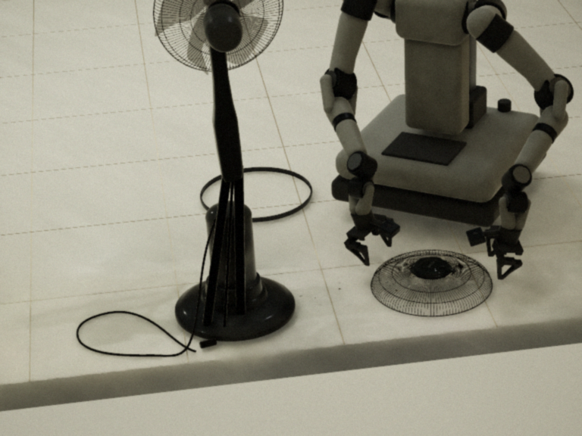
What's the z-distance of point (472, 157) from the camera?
450cm

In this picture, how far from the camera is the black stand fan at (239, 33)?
379cm

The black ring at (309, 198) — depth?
473cm

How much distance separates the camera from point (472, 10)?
435cm

